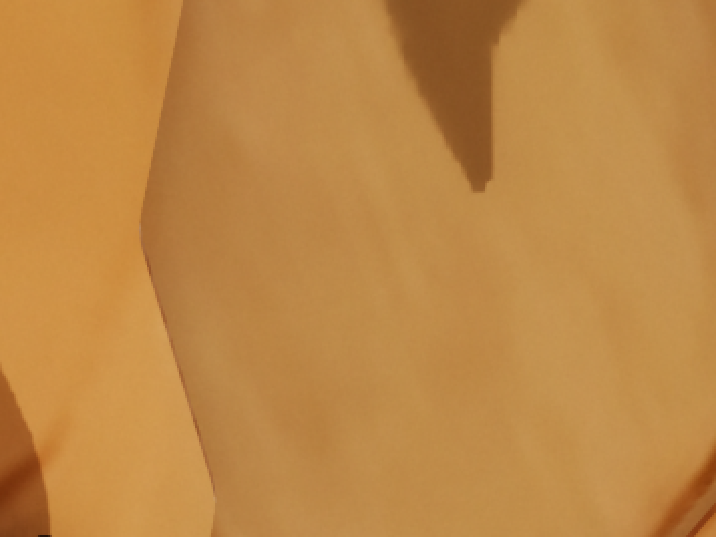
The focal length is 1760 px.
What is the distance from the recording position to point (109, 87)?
151mm

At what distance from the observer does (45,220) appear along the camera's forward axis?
0.151 m

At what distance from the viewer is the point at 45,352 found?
154 mm

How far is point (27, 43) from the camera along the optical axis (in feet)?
0.481

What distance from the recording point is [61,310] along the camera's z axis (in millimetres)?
154

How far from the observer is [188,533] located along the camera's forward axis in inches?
6.54
